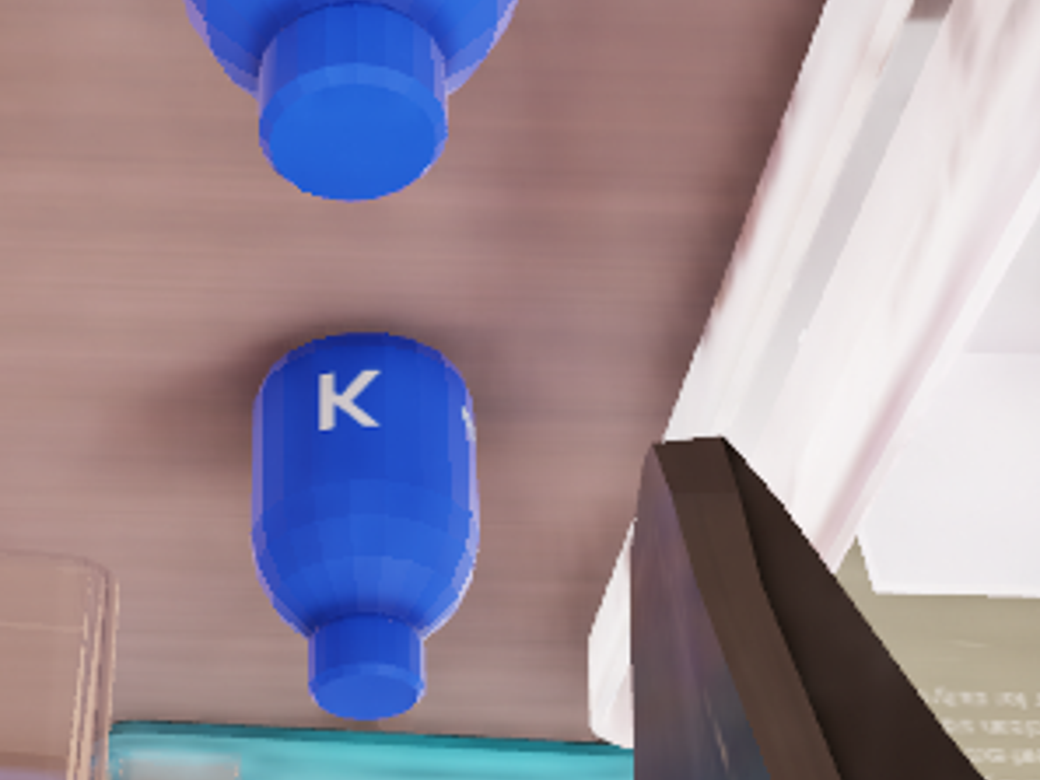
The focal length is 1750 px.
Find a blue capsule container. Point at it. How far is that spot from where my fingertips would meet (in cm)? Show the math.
Where the fingertips would meet: pixel (272, 617), depth: about 10.9 cm
Blue capsule container: pixel (407, 519), depth: about 19.0 cm
Forward = object depth - fingertip depth = 19.0 - 10.9 = 8.1 cm
Right of the fingertips: about 1.5 cm
Down from the fingertips: about -0.6 cm
Total distance = sqrt(forward^2 + right^2 + down^2) = sqrt(8.1^2 + 1.5^2 + (-0.6)^2) = 8.3 cm
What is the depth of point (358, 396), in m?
0.197
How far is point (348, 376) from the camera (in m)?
0.199
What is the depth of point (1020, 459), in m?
0.185
